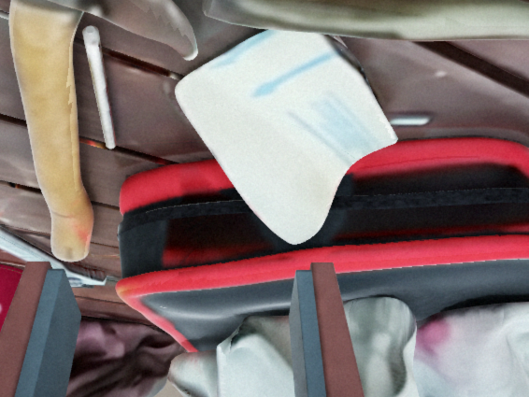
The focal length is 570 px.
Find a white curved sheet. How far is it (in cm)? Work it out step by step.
Pixel: (267, 125)
Edge pixels: (225, 172), (366, 76)
Size in pixels = √((366 − 225)² + (172 − 76)²) = 171 px
True size ≈ 7.2 cm
Distance = focal length × true size ÷ size in pixels = 570 × 7.2 ÷ 171 = 24.0 cm
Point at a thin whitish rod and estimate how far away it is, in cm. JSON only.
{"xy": [93, 36], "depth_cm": 20.7}
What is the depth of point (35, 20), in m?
0.184
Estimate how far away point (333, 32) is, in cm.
18.3
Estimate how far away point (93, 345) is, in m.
0.584
